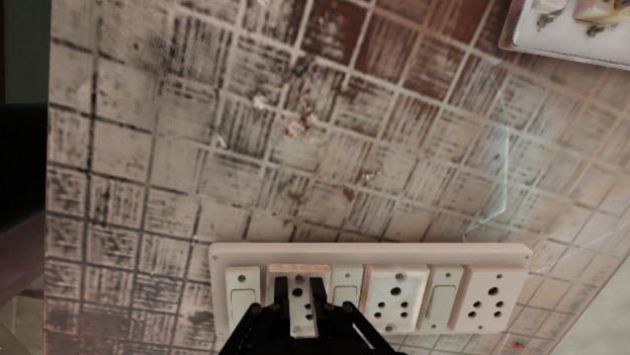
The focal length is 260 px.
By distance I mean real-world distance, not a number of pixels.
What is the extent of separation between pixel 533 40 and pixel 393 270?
160 mm

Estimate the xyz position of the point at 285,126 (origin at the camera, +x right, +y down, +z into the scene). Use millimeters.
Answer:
(-19, -31, 165)

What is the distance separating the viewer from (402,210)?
201mm

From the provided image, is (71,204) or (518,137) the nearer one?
(71,204)

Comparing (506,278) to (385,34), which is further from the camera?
(506,278)

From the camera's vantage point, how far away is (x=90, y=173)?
5.80 inches

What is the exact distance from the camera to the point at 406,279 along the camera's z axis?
186 mm

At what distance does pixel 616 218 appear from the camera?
24.7cm

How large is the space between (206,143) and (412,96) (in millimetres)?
131

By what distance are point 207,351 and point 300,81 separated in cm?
22.2

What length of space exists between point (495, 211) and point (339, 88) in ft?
0.52

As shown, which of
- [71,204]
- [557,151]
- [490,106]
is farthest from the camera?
[557,151]

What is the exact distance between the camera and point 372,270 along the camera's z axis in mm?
181

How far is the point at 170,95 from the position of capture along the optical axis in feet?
0.48

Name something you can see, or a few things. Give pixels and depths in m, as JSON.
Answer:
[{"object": "white socket module", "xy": [384, 306], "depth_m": 0.191}, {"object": "white switch module", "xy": [437, 309], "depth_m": 0.196}]

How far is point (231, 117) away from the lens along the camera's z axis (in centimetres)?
15.6

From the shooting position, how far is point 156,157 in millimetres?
153

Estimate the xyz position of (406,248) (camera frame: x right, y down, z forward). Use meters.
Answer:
(0.062, 0.050, 0.190)
